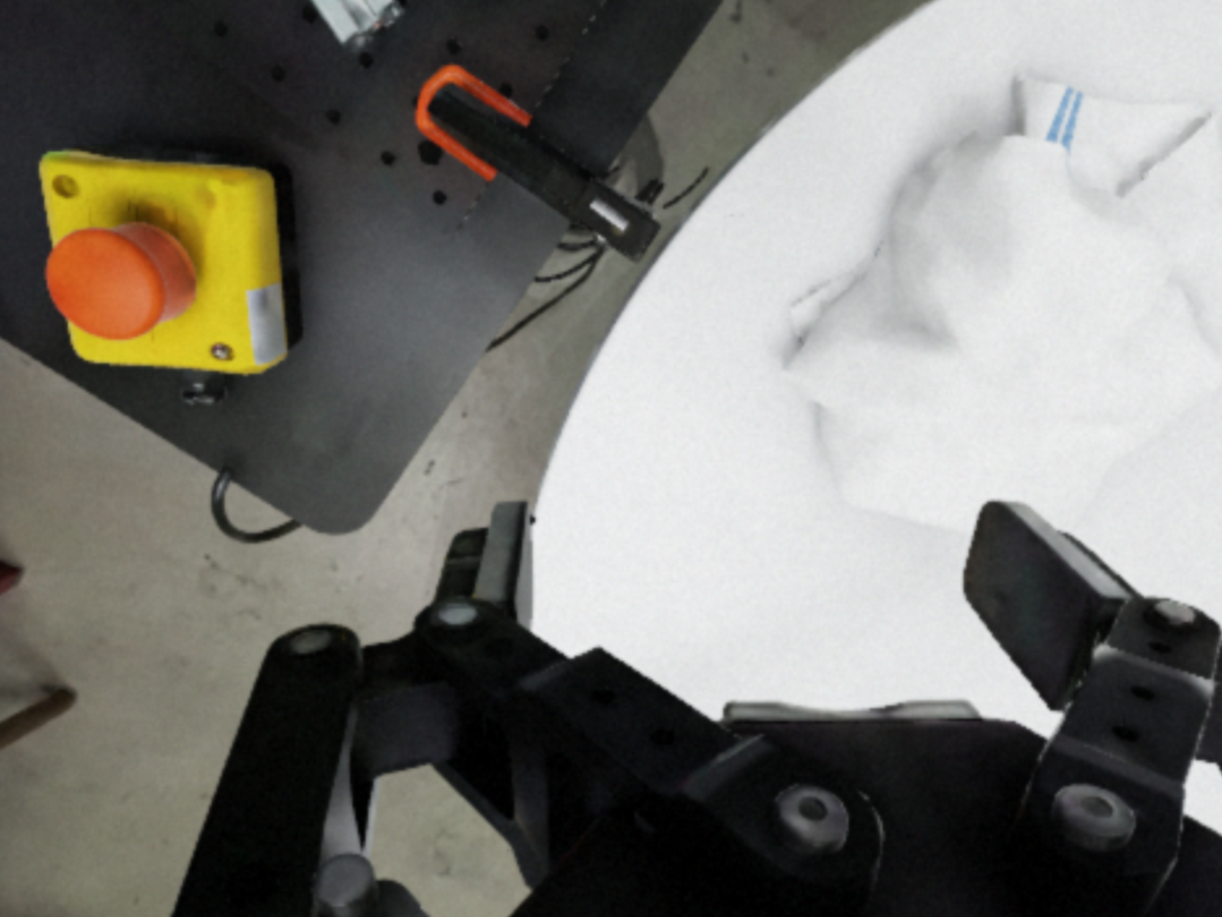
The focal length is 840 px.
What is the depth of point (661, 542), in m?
0.519
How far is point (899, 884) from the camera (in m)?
0.079
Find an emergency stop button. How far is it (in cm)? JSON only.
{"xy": [215, 223], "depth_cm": 31.2}
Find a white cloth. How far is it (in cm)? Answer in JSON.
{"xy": [1103, 223], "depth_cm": 37.0}
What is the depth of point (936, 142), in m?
0.440
